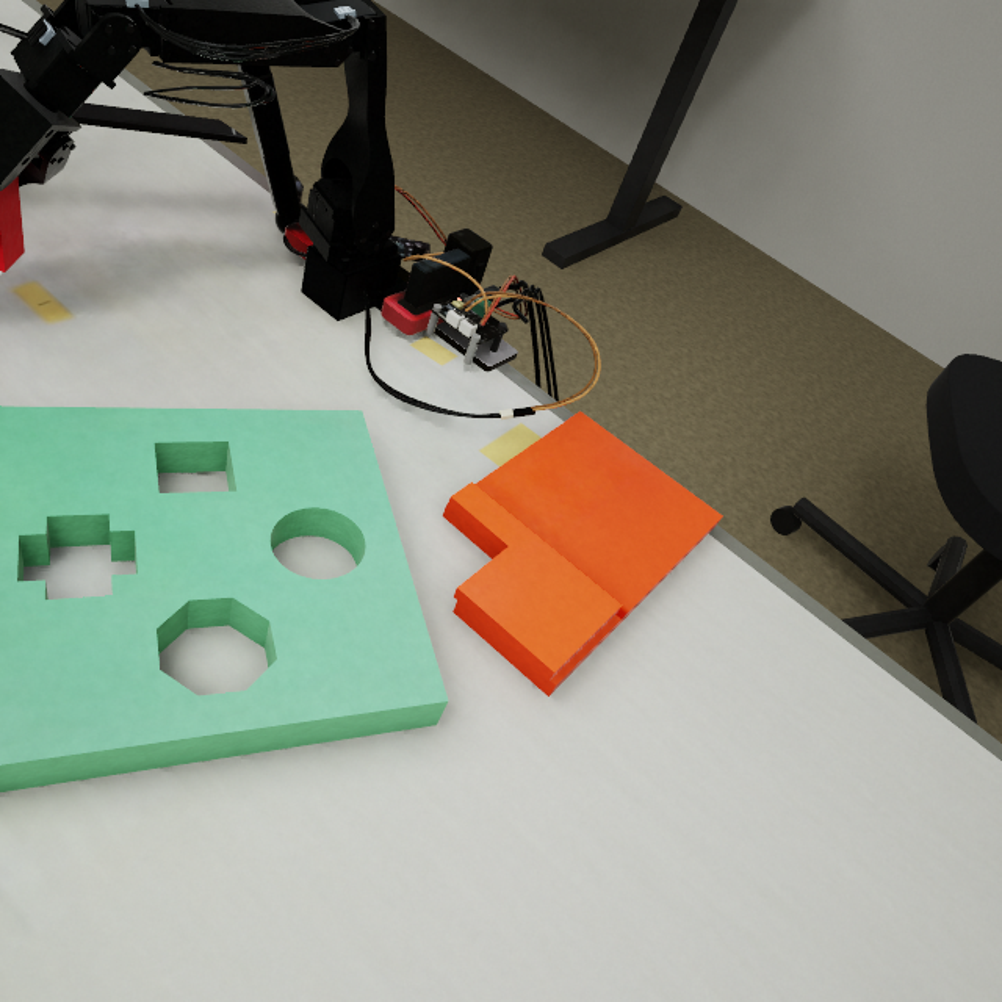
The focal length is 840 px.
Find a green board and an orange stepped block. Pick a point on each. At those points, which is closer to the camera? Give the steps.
Green board: at (191, 575), depth ≈ 34.5 cm
Orange stepped block: at (550, 570), depth ≈ 41.1 cm
Compare the depths: 34.5 < 41.1
Closer to the camera: green board
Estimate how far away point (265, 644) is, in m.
0.354
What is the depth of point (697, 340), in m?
2.111
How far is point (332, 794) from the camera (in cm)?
32.5
